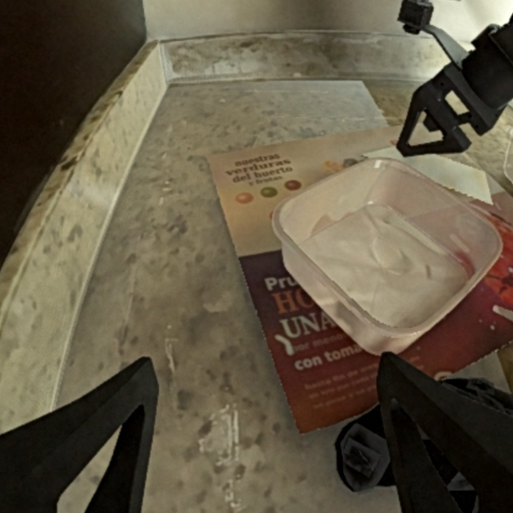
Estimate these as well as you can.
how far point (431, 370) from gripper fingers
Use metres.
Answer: 0.164
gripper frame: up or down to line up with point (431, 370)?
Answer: down
